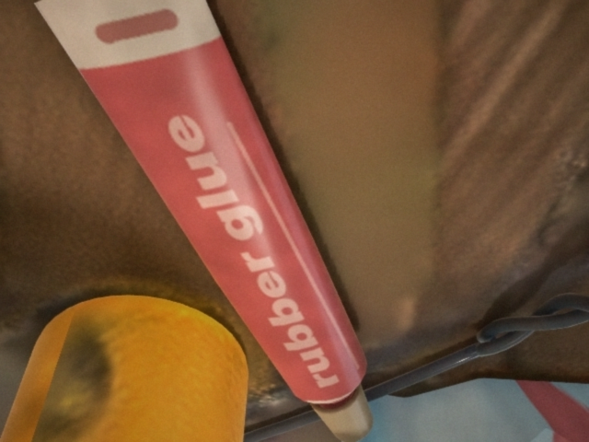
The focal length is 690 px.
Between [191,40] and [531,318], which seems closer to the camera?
[191,40]

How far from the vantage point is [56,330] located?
0.151 m

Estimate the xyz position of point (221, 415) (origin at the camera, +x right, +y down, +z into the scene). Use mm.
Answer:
(-15, 41, 145)

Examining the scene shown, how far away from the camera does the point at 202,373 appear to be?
0.480ft

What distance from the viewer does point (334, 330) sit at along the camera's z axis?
0.142m

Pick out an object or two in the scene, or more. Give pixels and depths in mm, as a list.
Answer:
- blue twisted cord [549,320]: 141 mm
- red glue tube [146,59]: 107 mm

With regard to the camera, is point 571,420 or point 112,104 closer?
point 112,104

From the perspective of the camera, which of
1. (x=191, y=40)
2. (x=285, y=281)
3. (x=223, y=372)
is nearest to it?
(x=191, y=40)

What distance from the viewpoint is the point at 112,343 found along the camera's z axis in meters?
0.143

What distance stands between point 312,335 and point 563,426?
6.8 cm

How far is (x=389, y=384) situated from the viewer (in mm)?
172

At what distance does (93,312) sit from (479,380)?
0.313 feet

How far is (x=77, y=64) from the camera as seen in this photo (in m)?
0.110

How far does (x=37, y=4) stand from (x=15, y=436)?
82 millimetres

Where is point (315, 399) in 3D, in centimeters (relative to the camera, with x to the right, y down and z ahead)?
(0.5, 3.9, 15.2)

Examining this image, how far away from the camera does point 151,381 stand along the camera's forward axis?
0.452 feet

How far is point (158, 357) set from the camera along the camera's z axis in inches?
5.61
